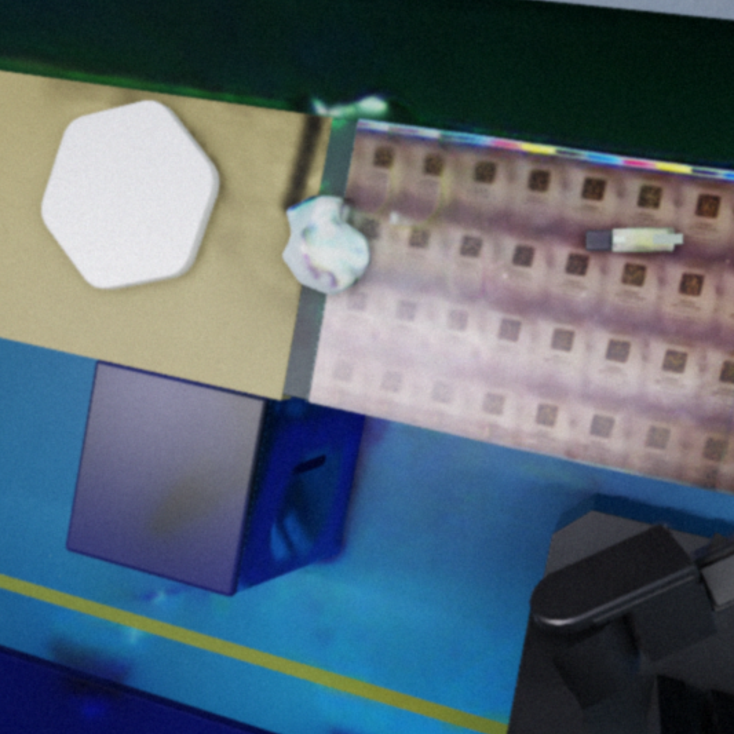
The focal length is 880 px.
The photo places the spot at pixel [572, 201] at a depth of 106.5 centimetres.
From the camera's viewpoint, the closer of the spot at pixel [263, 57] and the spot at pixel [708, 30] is the spot at pixel [708, 30].
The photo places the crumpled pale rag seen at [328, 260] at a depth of 111.4 centimetres.
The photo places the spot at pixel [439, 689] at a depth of 194.2 centimetres.
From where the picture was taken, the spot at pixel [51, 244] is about 127.1 centimetres away.
